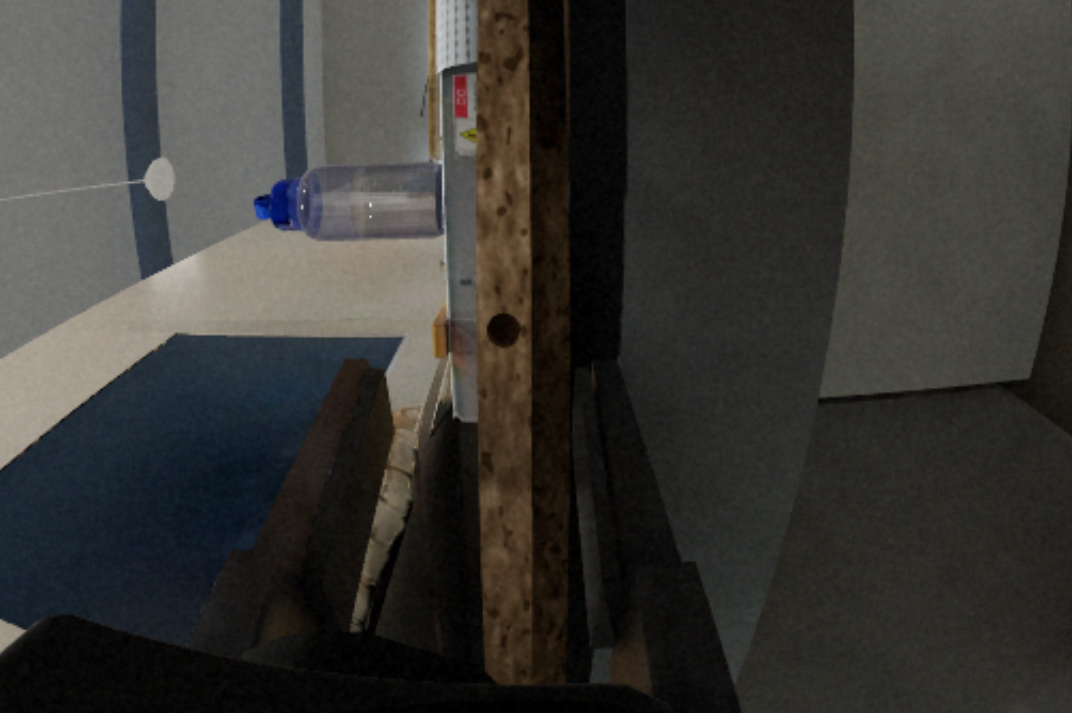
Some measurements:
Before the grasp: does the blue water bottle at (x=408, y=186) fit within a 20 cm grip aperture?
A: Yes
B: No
A
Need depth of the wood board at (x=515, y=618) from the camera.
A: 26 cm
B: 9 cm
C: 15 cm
B
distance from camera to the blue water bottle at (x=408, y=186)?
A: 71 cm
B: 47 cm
A
